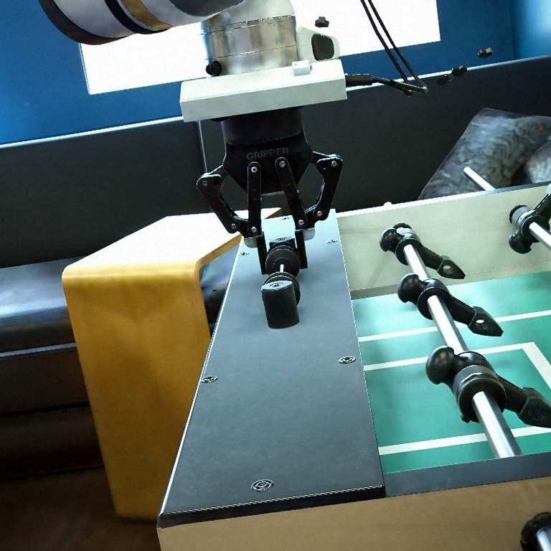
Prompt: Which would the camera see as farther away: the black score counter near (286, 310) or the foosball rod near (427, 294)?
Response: foosball rod

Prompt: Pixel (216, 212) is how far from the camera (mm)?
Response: 837

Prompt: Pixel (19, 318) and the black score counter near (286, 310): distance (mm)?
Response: 1867

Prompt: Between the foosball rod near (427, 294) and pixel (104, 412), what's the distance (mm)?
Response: 1471

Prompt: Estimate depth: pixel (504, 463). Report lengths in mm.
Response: 467

